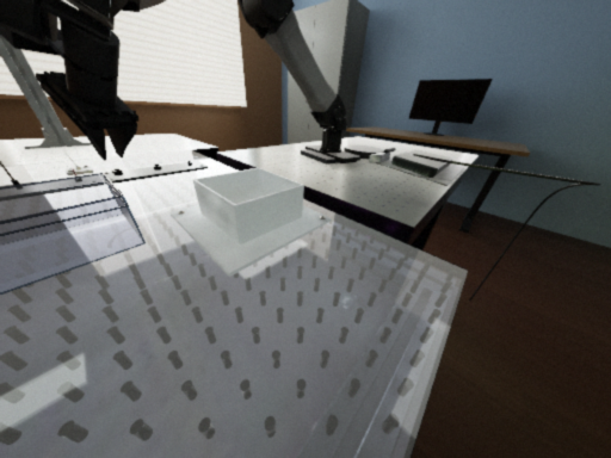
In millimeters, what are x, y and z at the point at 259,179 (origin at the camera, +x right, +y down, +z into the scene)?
(-80, -86, 338)

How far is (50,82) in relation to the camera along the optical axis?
303 millimetres

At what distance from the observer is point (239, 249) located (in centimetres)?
22.5

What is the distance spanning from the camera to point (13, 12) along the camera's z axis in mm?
228

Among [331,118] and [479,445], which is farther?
[479,445]

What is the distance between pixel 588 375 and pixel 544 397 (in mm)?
300

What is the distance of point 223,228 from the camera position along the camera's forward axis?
0.822ft

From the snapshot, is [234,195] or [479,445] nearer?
[234,195]

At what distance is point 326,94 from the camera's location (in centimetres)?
50.3

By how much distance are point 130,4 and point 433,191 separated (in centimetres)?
62.1

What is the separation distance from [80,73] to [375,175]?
55.9 cm

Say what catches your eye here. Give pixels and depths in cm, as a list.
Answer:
- clear container (82, 206): 18.1 cm
- white container (252, 215): 22.9 cm

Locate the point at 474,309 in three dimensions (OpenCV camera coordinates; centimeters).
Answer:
(95.3, 45.5, 109.9)

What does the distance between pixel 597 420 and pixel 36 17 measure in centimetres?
176.7

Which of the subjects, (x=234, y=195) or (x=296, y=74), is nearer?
(x=234, y=195)

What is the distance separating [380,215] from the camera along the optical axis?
314mm

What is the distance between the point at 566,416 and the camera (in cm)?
72.0

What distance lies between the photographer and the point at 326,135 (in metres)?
0.589
